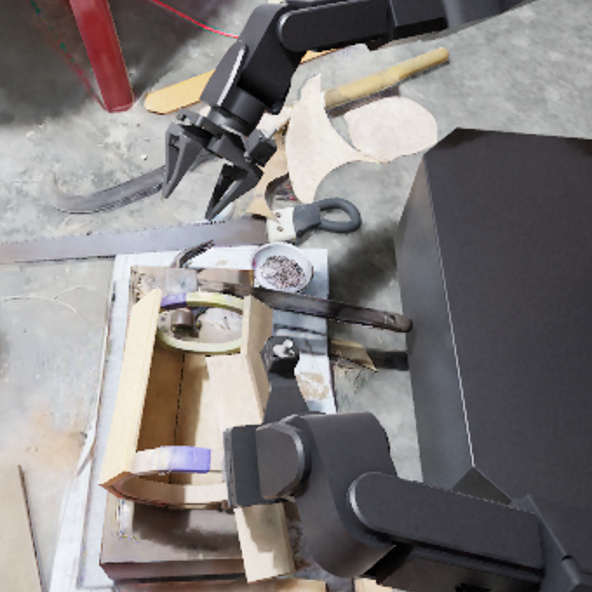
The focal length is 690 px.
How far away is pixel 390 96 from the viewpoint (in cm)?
144.0

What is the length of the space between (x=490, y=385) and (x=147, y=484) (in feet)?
1.400

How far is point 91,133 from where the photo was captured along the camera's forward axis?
1.302 m

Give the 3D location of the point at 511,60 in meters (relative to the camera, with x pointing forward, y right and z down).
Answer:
(1.550, 0.494, -0.538)

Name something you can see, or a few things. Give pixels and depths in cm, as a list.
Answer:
- hand saw (26, 253): 114.9 cm

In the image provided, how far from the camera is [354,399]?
106.5 centimetres

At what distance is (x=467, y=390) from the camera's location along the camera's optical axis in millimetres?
818

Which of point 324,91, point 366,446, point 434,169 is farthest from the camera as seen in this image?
point 324,91

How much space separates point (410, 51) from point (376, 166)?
0.361 metres

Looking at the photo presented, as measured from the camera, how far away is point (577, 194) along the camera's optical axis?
101.2 centimetres

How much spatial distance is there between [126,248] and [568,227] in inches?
27.44

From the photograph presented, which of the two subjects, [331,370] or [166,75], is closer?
[331,370]

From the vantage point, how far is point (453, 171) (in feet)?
3.312

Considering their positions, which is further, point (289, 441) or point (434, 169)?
point (434, 169)

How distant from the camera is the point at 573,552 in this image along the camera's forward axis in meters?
0.459

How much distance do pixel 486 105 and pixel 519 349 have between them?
77.9 centimetres

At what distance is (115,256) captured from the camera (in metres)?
1.166

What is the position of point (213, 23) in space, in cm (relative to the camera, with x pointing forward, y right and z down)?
(149.9, -16.6, -56.9)
